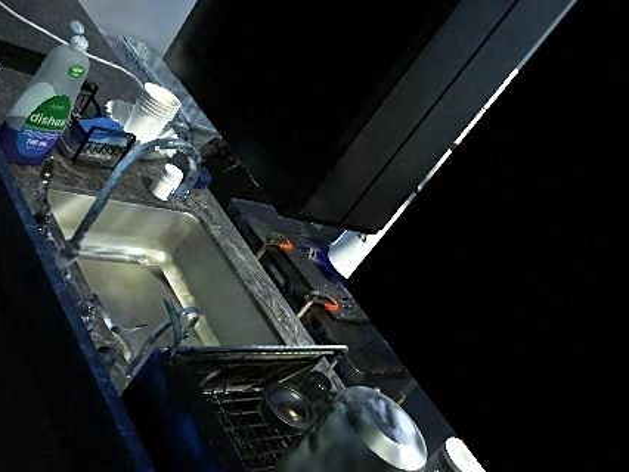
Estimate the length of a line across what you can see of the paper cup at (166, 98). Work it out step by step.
Actual span ~ 8.5 cm
Opposite edges: (145, 88), (180, 105)
Span in the image = sqrt((180 - 145)**2 + (105 - 88)**2) = 39 px
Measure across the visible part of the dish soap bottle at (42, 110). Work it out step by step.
Actual span ~ 24.2 cm
Opposite edges: (12, 163), (77, 50)
Span in the image = sqrt((77 - 12)**2 + (163 - 50)**2) = 130 px
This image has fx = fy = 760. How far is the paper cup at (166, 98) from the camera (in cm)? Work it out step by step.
Depth = focal length * actual span / span in the image = 760 * 8.5 / 39 = 165.6 cm
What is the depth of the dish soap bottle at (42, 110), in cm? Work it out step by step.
Depth = focal length * actual span / span in the image = 760 * 24.2 / 130 = 141.5 cm
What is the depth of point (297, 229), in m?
2.07
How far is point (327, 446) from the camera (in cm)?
96.8
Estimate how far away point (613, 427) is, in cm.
50.4
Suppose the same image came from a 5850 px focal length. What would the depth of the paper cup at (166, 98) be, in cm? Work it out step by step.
Depth = focal length * actual span / span in the image = 5850 * 8.5 / 39 = 1275.0 cm
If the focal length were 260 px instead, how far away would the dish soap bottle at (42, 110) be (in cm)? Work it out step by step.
Depth = focal length * actual span / span in the image = 260 * 24.2 / 130 = 48.4 cm
